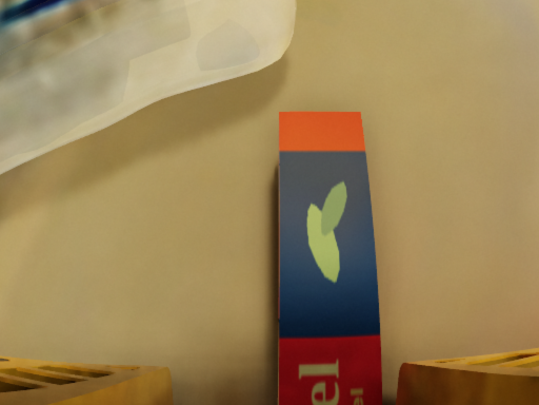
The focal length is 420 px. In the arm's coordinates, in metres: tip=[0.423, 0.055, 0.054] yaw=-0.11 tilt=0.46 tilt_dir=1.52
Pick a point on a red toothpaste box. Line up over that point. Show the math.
Red toothpaste box: at (321, 177)
Where the gripper would land: (285, 387)
Gap right in the image ~ 0.008 m
Gap up in the image ~ 0.045 m
Image right, in the arm's axes = (cos(yaw), sin(yaw)) = (cos(-0.11), sin(-0.11)) = (0.994, -0.110)
Image up, in the arm's axes = (-sin(yaw), cos(yaw)) = (0.110, 0.994)
Move = gap right * image right + gap up * image up = 0.008 * (0.994, -0.110) + 0.045 * (0.110, 0.994) = (0.013, 0.044) m
Target = tip + move = (0.423, 0.055) + (0.013, 0.044) = (0.436, 0.099) m
Length of the move = sqrt(0.013**2 + 0.044**2) = 0.046 m
Lined up already (within 0.02 m)? 0.046 >= 0.02, so no
